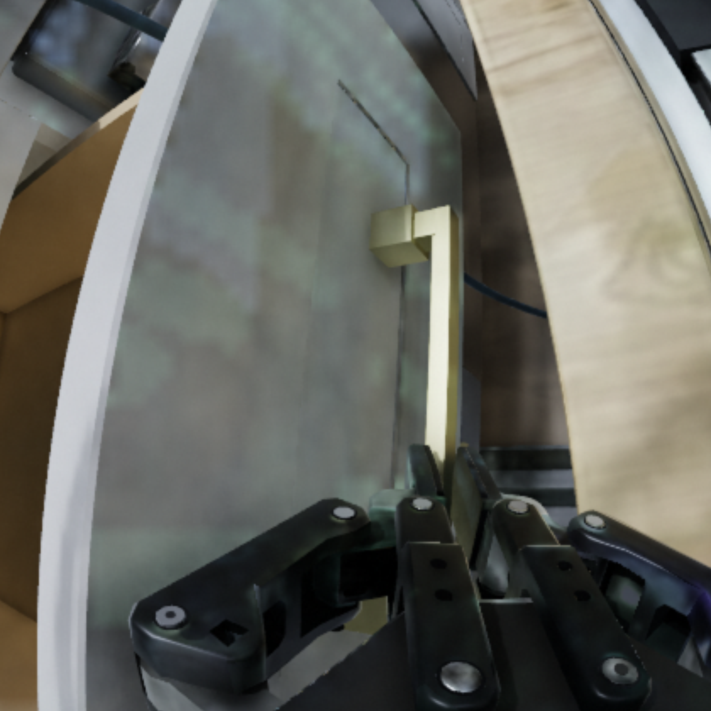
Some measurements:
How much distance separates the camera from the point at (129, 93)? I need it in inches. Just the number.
12.0
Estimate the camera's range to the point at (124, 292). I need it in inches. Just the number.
4.0
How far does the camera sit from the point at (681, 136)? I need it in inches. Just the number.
6.0
